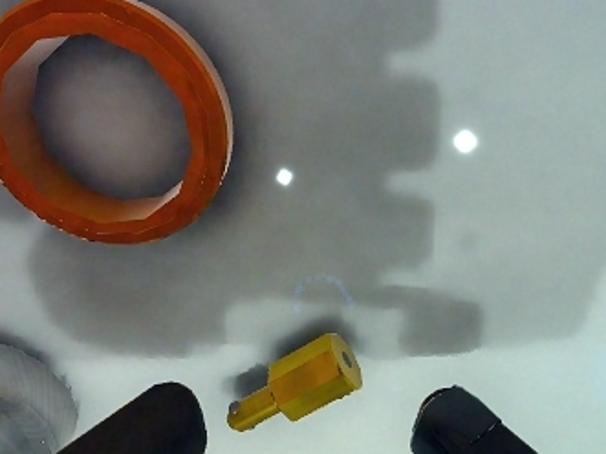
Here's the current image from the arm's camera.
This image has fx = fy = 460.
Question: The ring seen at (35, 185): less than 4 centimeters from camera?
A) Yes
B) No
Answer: B

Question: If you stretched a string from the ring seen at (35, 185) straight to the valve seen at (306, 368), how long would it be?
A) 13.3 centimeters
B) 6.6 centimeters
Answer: B

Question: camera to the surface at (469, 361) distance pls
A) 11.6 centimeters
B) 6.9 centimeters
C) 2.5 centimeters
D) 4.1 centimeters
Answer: A

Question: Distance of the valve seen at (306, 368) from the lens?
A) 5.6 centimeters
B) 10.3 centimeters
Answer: B

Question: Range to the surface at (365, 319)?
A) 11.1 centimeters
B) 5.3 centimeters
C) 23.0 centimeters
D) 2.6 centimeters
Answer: A

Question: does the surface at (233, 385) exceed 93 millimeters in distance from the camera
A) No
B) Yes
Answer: B

